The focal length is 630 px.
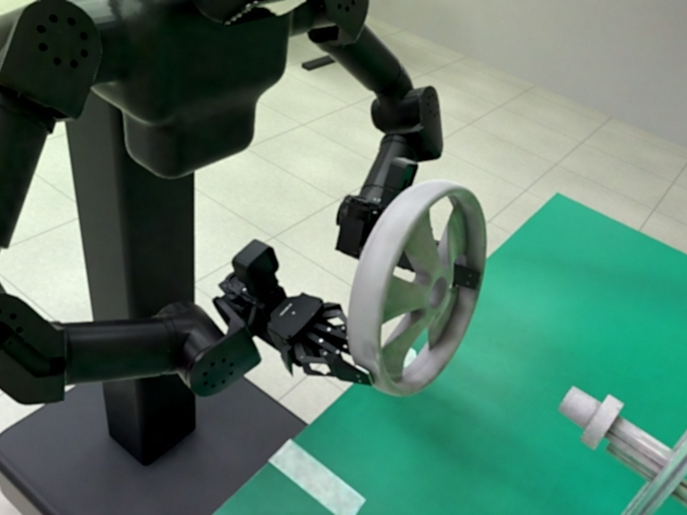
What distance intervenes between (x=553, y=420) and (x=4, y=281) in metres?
1.996

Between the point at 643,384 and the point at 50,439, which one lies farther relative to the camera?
the point at 50,439

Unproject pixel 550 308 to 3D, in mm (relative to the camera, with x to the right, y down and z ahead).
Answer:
(441, 110, 1307)

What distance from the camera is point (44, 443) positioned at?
1.538m

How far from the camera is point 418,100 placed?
46.16 inches

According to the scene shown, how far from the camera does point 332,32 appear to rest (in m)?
1.048

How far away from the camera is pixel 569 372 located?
1167mm

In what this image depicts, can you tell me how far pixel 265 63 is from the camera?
91.7cm

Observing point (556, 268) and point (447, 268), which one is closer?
point (447, 268)

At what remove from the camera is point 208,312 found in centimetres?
231.3

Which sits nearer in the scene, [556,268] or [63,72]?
[63,72]

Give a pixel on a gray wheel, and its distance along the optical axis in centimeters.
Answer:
(389, 296), 76.9 centimeters

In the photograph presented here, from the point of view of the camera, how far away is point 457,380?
111.5 centimetres

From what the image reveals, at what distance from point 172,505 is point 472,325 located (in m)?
0.807

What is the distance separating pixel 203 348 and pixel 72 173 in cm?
49.3

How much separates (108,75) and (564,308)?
3.241 ft

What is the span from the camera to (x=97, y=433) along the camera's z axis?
1.576 m

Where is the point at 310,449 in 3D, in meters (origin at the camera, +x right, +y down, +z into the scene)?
(-0.049, 0.295, 0.967)
